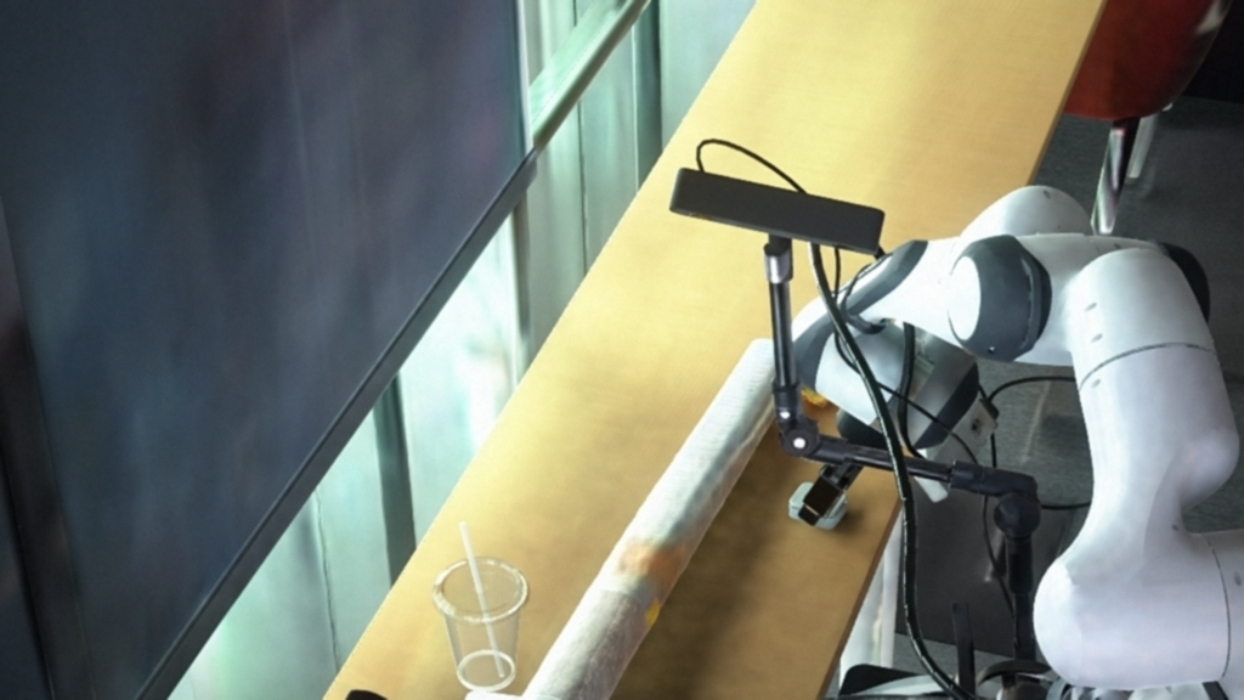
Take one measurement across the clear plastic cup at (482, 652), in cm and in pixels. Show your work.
Physical span ≈ 6.3 cm
Edges: (453, 655), (517, 650)
Apparent span = √((517 − 453)² + (655 − 650)²) = 64 px
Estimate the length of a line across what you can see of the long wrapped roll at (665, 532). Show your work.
Physical span ≈ 7.2 cm
Edges: (636, 514), (695, 550)
Apparent span = √((695 − 636)² + (550 − 514)²) = 69 px
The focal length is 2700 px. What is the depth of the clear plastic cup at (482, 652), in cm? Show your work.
Depth = focal length × physical span ÷ apparent span = 2700 × 6.3 ÷ 64 = 265.8 cm
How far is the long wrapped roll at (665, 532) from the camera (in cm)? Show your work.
Depth = focal length × physical span ÷ apparent span = 2700 × 7.2 ÷ 69 = 281.7 cm
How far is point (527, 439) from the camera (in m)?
2.991
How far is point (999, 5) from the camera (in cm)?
377.0
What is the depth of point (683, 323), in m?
3.164
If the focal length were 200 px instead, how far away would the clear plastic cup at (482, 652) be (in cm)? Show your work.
Depth = focal length × physical span ÷ apparent span = 200 × 6.3 ÷ 64 = 19.7 cm
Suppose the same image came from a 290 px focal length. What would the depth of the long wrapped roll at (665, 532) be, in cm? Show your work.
Depth = focal length × physical span ÷ apparent span = 290 × 7.2 ÷ 69 = 30.3 cm
